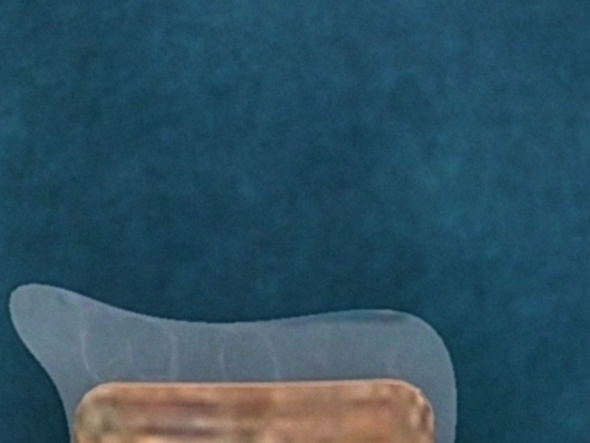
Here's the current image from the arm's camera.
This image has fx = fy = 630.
Depth reading at the spot at pixel 359,117 (centimeters)? Digits only.
15.3
what is distance of the spot at pixel 480,211 to the camera
Answer in centimeters. Digits only.
15.1
camera to the spot at pixel 468,80 distance pls
Answer in centimeters. Digits only.
15.5
Give me the direct distance from the spot at pixel 220,154 to the spot at pixel 359,117. Answer in centimeters. Digits only.
3.5
How far from the spot at pixel 468,80 is the spot at pixel 480,211 (centimeters)? Digits only.
3.4
Find the depth of the spot at pixel 220,154. Answer in centimeters. Digits only.
15.2
